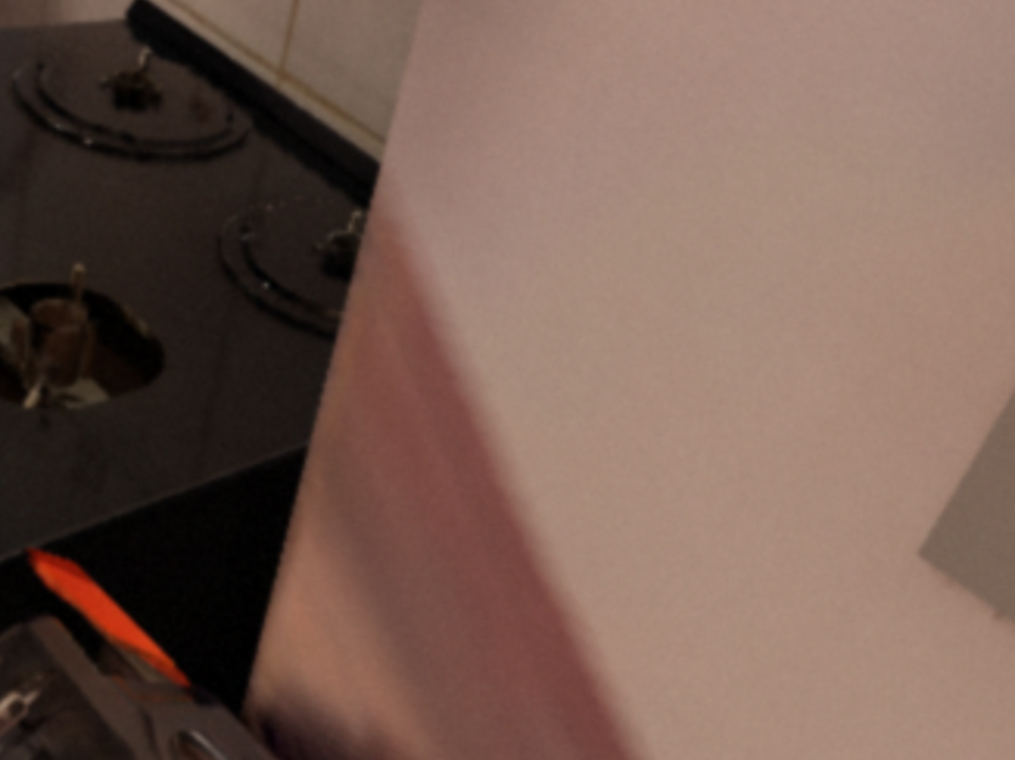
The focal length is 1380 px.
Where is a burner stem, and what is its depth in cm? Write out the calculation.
Location: (45, 347)
Opposite edges: (37, 302), (84, 379)
Apparent span = √((84 − 37)² + (379 − 302)²) = 90 px
True span ≈ 4.7 cm
Distance from the camera = focal length × true span ÷ apparent span = 1380 × 4.7 ÷ 90 = 72.1 cm
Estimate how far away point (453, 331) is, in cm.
42.3
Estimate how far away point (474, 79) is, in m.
0.391
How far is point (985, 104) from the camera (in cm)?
29.6
